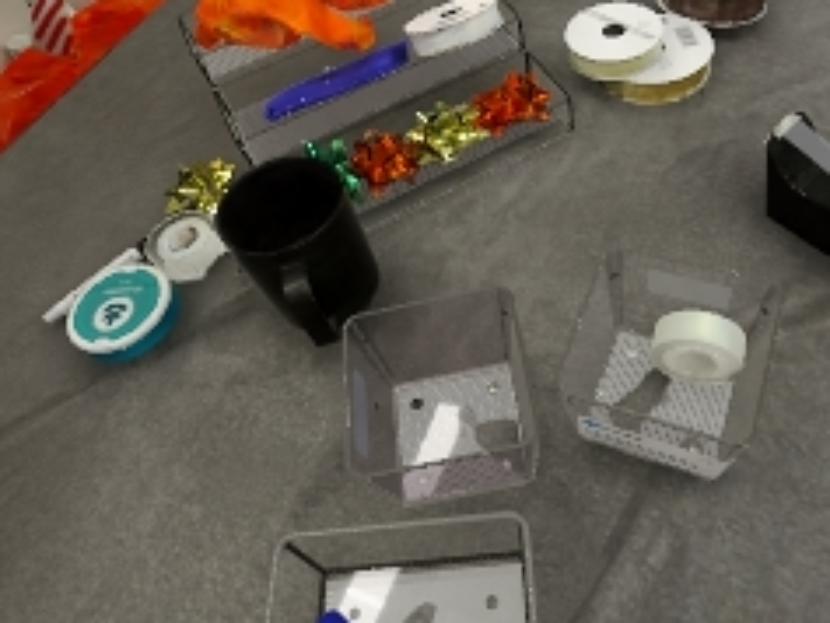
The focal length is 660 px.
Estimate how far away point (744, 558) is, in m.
0.356
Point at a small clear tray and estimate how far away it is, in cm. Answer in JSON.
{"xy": [460, 414], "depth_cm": 42.2}
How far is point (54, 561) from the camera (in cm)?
41.0
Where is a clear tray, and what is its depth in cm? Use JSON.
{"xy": [618, 285], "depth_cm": 40.8}
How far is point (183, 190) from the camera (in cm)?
54.4
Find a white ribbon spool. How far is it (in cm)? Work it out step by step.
Location: (607, 57)
Opposite edges: (567, 42), (661, 42)
Apparent size = 661 − 567 = 94 px
True size ≈ 7.8 cm
Depth = focal length × true size / apparent size = 660 × 7.8 / 94 = 54.8 cm
